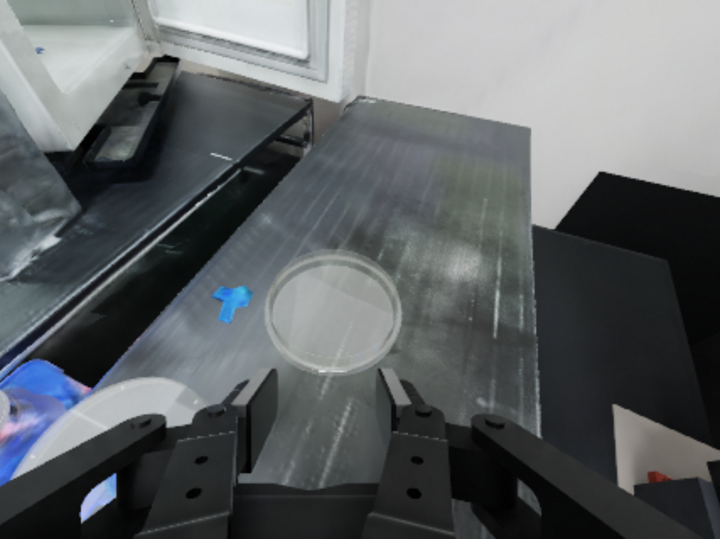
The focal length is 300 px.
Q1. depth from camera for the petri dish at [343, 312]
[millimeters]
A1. It's 214 millimeters away.

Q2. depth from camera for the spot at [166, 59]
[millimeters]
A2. It's 470 millimeters away.

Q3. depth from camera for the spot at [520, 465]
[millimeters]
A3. It's 70 millimeters away.

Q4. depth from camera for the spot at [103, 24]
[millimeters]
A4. It's 394 millimeters away.

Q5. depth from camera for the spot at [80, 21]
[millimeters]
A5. It's 388 millimeters away.

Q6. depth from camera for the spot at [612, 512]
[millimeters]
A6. It's 57 millimeters away.

